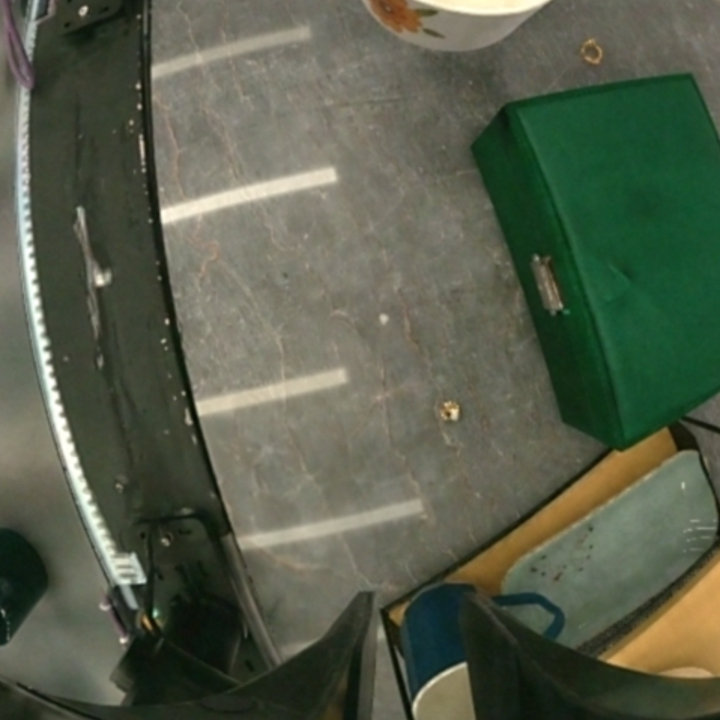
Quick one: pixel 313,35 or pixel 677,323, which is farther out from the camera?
pixel 313,35

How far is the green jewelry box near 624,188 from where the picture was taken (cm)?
23.3

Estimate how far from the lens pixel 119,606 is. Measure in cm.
35.3

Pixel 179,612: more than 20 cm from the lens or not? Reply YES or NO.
YES

